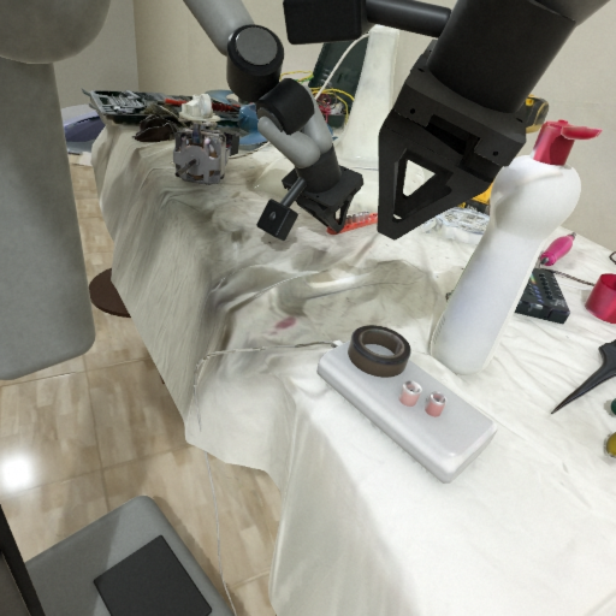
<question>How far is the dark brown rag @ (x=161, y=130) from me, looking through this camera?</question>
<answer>About 98.5 centimetres.</answer>
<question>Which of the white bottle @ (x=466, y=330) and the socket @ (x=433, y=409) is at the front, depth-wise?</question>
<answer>The socket sits closer.</answer>
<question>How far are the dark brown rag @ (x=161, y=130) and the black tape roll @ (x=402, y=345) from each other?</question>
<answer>82.1 centimetres or so.</answer>
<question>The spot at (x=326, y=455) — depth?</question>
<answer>The depth is 36.1 centimetres.</answer>
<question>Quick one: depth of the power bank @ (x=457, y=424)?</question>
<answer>It's 36.0 centimetres away.</answer>
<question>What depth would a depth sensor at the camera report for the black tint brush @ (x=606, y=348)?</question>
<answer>The camera is 52.3 centimetres from the black tint brush @ (x=606, y=348).</answer>
